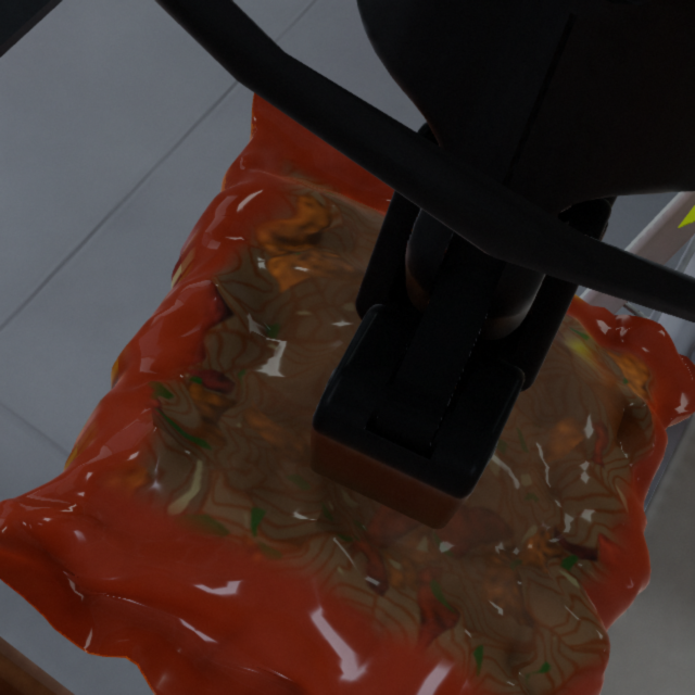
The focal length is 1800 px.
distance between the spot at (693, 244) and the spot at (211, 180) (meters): 1.073
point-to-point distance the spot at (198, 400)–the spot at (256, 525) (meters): 0.031
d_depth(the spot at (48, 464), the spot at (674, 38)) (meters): 1.185
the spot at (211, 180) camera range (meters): 1.653
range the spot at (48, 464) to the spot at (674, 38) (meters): 1.226
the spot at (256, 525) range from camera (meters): 0.344
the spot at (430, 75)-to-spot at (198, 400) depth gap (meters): 0.097
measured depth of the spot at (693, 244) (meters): 0.615
